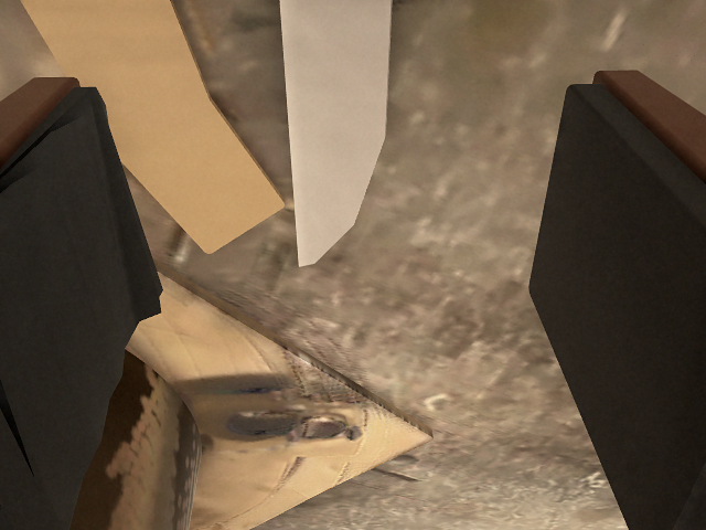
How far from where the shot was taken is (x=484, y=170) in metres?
0.130

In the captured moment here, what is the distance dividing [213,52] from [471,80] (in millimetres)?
47

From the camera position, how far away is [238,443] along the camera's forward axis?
190 millimetres

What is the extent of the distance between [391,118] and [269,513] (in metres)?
0.156

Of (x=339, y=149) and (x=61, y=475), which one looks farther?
(x=339, y=149)

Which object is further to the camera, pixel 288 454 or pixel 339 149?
pixel 288 454

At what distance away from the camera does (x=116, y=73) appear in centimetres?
11.1

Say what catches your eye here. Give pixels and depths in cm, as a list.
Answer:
- grey knife blade [353, 96]: 11.5 cm

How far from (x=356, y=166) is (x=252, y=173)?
0.068 ft

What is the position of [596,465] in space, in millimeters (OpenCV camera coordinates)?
(81, 67, 211)

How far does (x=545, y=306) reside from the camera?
0.069 meters

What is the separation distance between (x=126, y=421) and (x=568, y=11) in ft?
0.419

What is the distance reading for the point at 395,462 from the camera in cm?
20.6

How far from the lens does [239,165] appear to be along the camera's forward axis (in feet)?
0.407

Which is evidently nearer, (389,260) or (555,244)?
(555,244)

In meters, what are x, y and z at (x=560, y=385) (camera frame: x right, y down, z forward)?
(0.059, 0.034, 0.180)

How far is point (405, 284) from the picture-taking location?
151 millimetres

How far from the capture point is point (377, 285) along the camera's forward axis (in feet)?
0.496
